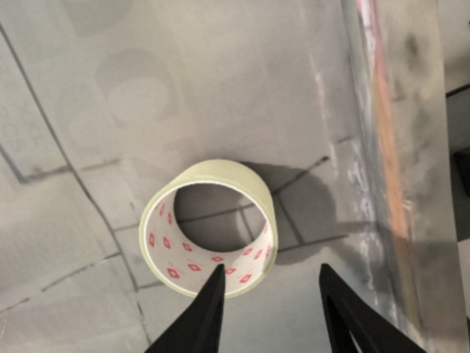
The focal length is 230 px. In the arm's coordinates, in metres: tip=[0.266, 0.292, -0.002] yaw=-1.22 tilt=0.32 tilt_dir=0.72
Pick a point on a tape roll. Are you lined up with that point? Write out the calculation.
Tape roll: pixel (165, 246)
Spot straight below the gripper: (274, 254)
Gap right in the image ≈ -0.078 m
Gap up in the image ≈ -0.006 m (measured in the arm's xy plane; from this camera angle, the point appears above the landing spot)
Image right, in the arm's axes = (cos(yaw), sin(yaw)) = (cos(-1.22), sin(-1.22)) = (0.344, -0.939)
Image up, in the arm's axes = (-sin(yaw), cos(yaw)) = (0.939, 0.344)
Move = gap right × image right + gap up × image up = -0.078 × (0.344, -0.939) + (-0.006) × (0.939, 0.344) = (-0.032, 0.071) m
New position = tip + move = (0.266, 0.292) + (-0.032, 0.071) = (0.234, 0.363) m
Distance to move = √((-0.032)² + 0.071²) = 0.078 m
Lined up (within 0.02 m)? 0.078 ≥ 0.02, so no
